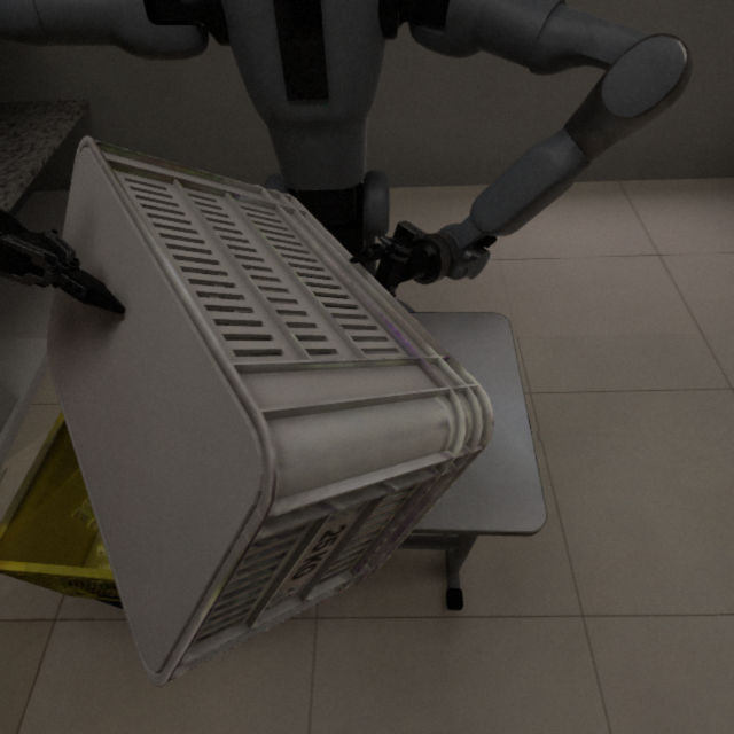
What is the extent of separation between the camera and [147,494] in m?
0.456

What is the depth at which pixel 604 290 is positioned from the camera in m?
2.072

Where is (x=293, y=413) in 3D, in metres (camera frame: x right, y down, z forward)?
(-0.055, 0.034, 0.342)

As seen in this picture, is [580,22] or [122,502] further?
[580,22]

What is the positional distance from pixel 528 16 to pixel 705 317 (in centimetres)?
181.0

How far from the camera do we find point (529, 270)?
7.115 ft

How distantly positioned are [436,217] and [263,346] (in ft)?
7.283

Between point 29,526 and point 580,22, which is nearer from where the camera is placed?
point 580,22

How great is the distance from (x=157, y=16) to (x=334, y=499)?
31.14 inches

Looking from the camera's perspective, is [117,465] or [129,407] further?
[117,465]

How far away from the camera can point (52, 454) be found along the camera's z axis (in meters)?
1.039

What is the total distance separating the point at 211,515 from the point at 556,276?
2.104 meters

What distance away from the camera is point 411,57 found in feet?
6.807

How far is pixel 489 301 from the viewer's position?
2.063m

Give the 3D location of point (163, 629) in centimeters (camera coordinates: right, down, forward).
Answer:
(-19.4, 25.0, 44.0)

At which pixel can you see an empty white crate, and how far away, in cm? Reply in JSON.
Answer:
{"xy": [319, 444], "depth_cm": 34.8}

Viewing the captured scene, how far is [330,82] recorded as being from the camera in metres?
0.749

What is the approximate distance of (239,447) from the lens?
1.087 ft
